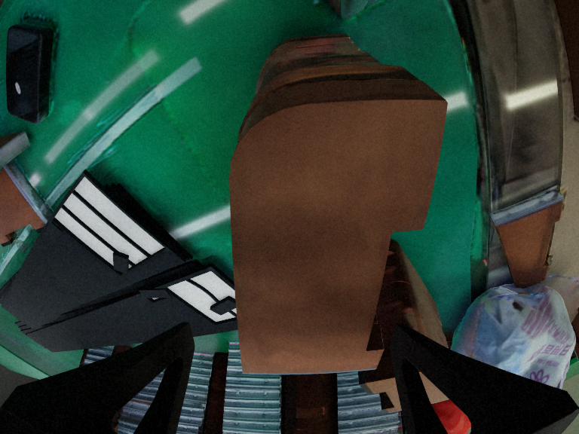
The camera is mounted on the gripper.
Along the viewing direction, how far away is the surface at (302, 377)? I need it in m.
0.349 metres
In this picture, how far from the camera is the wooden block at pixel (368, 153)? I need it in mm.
61 millimetres
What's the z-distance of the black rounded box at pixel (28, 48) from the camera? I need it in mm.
121 millimetres
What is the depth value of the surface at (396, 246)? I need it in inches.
9.7 inches
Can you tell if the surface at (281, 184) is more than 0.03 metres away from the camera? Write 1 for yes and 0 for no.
1
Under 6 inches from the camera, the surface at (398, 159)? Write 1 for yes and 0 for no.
1
